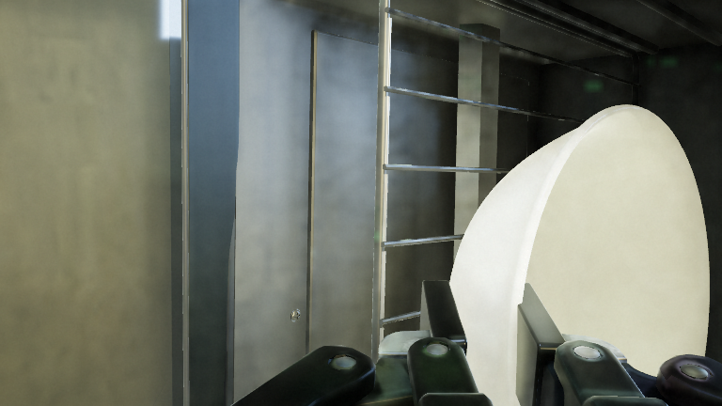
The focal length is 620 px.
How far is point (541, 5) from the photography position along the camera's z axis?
0.23 metres

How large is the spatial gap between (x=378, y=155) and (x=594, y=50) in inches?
7.60

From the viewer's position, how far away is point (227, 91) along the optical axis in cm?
21.0

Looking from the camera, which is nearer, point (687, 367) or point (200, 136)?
point (687, 367)

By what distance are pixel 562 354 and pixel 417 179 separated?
0.549 feet

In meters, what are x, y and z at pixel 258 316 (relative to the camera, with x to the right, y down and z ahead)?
(-0.037, 0.041, 0.225)

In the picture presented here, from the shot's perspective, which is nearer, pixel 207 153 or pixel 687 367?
pixel 687 367

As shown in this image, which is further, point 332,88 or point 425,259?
point 425,259

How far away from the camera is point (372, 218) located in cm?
26.3

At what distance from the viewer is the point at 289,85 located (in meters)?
0.23

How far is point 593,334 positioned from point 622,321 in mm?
13

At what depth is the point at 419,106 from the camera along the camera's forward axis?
0.927ft

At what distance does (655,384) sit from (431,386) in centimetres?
4.6

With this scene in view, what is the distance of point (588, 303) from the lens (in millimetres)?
251

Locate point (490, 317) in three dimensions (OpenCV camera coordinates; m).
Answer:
(0.034, 0.030, 0.161)

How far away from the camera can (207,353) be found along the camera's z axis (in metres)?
0.21

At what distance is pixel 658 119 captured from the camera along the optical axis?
0.20 m

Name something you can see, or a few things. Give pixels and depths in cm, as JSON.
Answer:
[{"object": "metal rack", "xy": [381, 165], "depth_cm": 18.1}]
